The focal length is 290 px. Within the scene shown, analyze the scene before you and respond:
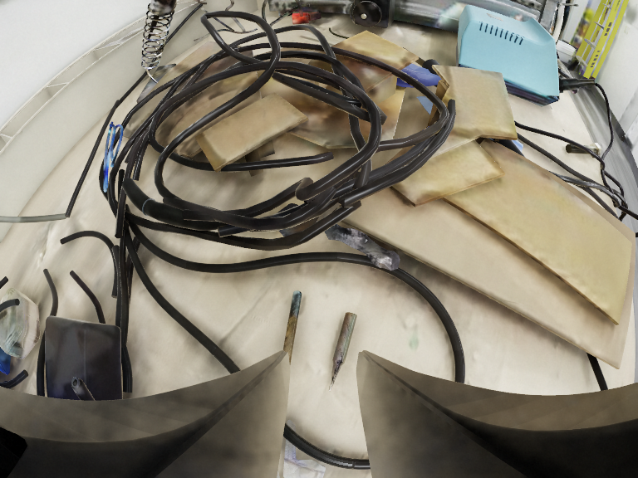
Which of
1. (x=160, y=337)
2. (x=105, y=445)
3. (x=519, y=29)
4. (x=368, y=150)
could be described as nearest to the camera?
(x=105, y=445)

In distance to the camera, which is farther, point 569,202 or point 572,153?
point 572,153

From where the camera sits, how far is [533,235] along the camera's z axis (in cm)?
13.7

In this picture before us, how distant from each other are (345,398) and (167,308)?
0.11 meters

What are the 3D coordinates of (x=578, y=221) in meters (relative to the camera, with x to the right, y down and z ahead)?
(0.167, -0.011, 0.135)

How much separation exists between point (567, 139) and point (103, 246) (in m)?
0.44

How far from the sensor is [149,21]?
0.37m

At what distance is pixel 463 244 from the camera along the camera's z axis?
145mm

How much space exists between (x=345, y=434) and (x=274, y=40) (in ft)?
0.75

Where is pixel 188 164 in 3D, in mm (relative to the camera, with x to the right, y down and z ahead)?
(-89, -51, 182)

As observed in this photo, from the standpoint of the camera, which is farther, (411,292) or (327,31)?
(327,31)

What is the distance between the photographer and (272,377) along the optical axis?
6.1cm

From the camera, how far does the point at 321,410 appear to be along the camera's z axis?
0.423 ft

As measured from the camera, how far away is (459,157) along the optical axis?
0.529ft

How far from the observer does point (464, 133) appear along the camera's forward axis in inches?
6.31

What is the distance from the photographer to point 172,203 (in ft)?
0.49

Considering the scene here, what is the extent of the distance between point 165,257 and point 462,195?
187mm
